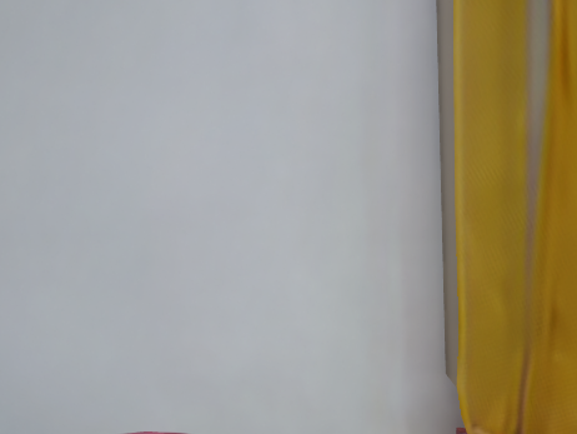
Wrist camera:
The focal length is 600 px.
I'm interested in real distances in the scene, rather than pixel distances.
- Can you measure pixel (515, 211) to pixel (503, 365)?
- 10.1 cm
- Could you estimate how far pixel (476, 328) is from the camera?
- 39.0 cm
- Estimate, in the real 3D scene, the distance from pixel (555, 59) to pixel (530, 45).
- 1.8 cm
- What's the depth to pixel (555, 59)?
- 38.7 cm
